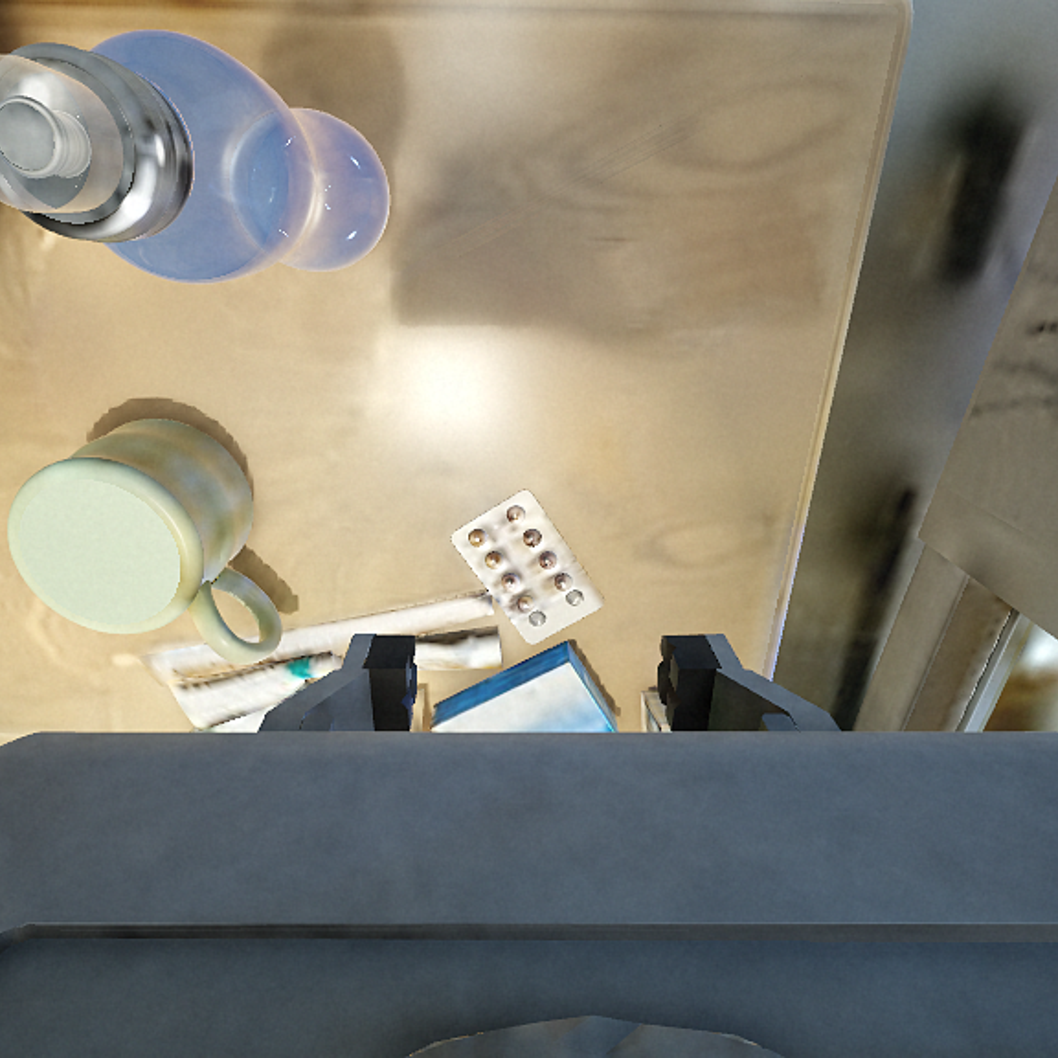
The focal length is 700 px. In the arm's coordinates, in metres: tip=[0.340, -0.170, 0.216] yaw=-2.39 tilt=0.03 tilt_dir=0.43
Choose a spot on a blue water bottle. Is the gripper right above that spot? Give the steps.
Blue water bottle: pixel (333, 204)
Where the gripper would land: (527, 415)
Error right in the picture ~ -0.080 m
Error up in the picture ~ 0.108 m
Picture right, in the arm's axes = (cos(yaw), sin(yaw)) = (cos(-2.39), sin(-2.39)) = (-0.731, -0.683)
Picture up, in the arm's axes = (-sin(yaw), cos(yaw)) = (0.683, -0.731)
Move = error right * picture right + error up * picture up = -0.080 * (-0.731, -0.683) + 0.108 * (0.683, -0.731) = (0.132, -0.024) m
New position = tip + move = (0.340, -0.170) + (0.132, -0.024) = (0.472, -0.194) m
Length of the move = sqrt(0.132**2 + (-0.024)**2) = 0.134 m
Lined up (within 0.02 m)? 0.134 >= 0.02, so no
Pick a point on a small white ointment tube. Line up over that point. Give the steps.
Small white ointment tube: pixel (485, 641)
Where the gripper would land: (527, 415)
Error right in the picture ~ -0.025 m
Error up in the picture ~ -0.148 m
Picture right, in the arm's axes = (cos(yaw), sin(yaw)) = (cos(-2.39), sin(-2.39)) = (-0.731, -0.683)
Picture up, in the arm's axes = (-sin(yaw), cos(yaw)) = (0.683, -0.731)
Move = error right * picture right + error up * picture up = -0.025 * (-0.731, -0.683) + (-0.148) * (0.683, -0.731) = (-0.083, 0.125) m
New position = tip + move = (0.340, -0.170) + (-0.083, 0.125) = (0.257, -0.045) m
Length of the move = sqrt((-0.083)**2 + 0.125**2) = 0.150 m
Lined up before the move (within 0.02 m)? 0.150 >= 0.02, so no
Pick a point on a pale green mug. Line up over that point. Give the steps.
Pale green mug: pixel (109, 533)
Where the gripper would land: (527, 415)
Error right in the picture ~ -0.211 m
Error up in the picture ~ -0.043 m
Picture right, in the arm's axes = (cos(yaw), sin(yaw)) = (cos(-2.39), sin(-2.39)) = (-0.731, -0.683)
Picture up, in the arm's axes = (-sin(yaw), cos(yaw)) = (0.683, -0.731)
Move = error right * picture right + error up * picture up = -0.211 * (-0.731, -0.683) + (-0.043) * (0.683, -0.731) = (0.125, 0.176) m
New position = tip + move = (0.340, -0.170) + (0.125, 0.176) = (0.465, 0.006) m
Length of the move = sqrt(0.125**2 + 0.176**2) = 0.216 m
Lined up before the move (within 0.02 m)? 0.216 >= 0.02, so no
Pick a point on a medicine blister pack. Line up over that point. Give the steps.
Medicine blister pack: pixel (518, 557)
Where the gripper would land: (527, 415)
Error right in the picture ~ -0.004 m
Error up in the picture ~ -0.091 m
Picture right, in the arm's axes = (cos(yaw), sin(yaw)) = (cos(-2.39), sin(-2.39)) = (-0.731, -0.683)
Picture up, in the arm's axes = (-sin(yaw), cos(yaw)) = (0.683, -0.731)
Move = error right * picture right + error up * picture up = -0.004 * (-0.731, -0.683) + (-0.091) * (0.683, -0.731) = (-0.059, 0.069) m
New position = tip + move = (0.340, -0.170) + (-0.059, 0.069) = (0.281, -0.101) m
Length of the move = sqrt((-0.059)**2 + 0.069**2) = 0.091 m
Lined up before the move (within 0.02 m)? 0.091 >= 0.02, so no
